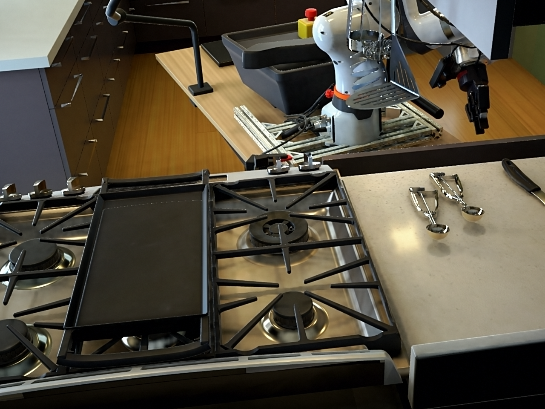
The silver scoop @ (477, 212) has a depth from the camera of one hundred thirty centimetres.
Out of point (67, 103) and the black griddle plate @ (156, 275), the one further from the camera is point (67, 103).
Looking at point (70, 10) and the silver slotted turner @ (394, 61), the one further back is point (70, 10).
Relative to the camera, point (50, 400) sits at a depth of ninety-two centimetres.
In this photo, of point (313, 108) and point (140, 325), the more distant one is point (313, 108).
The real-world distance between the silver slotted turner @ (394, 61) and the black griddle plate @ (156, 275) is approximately fifty-three centimetres.
